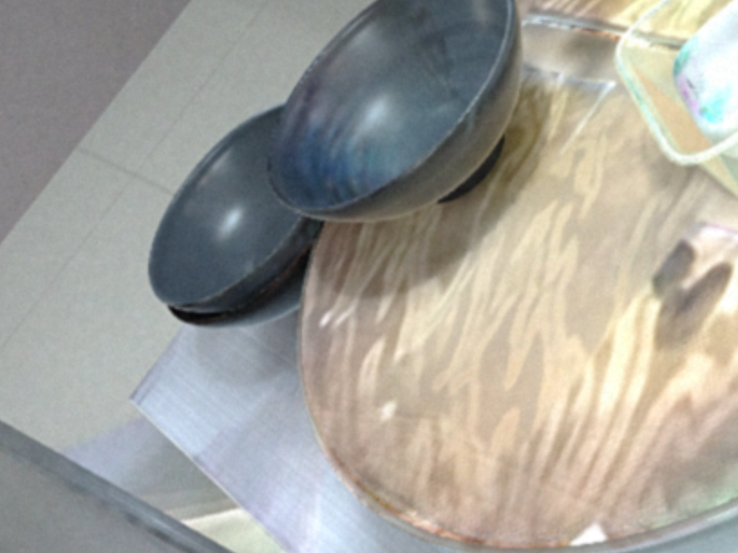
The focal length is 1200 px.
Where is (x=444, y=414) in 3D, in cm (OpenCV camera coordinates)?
(3.8, 7.0, 60.9)

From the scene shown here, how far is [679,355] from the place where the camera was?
52.6cm

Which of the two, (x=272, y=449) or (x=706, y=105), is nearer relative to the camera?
(x=706, y=105)

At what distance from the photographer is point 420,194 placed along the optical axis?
638 mm

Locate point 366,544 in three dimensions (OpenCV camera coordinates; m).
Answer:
(-0.001, 0.158, 0.715)

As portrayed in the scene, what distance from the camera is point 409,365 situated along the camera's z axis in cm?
64.9

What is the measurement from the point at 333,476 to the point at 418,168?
0.242 meters

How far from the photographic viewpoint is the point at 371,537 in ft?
2.345

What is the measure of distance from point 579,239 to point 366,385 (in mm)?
145

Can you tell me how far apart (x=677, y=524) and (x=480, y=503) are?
0.107 metres

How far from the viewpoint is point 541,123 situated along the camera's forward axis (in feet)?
2.269

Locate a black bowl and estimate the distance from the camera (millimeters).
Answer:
(340,143), 751 millimeters

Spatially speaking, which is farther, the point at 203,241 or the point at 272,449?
the point at 203,241

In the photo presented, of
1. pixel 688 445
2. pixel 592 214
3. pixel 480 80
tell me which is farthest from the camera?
pixel 480 80

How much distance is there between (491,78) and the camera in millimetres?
614

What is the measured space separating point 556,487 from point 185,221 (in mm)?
473

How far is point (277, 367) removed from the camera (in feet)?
2.883

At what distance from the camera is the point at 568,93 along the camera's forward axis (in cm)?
69.1
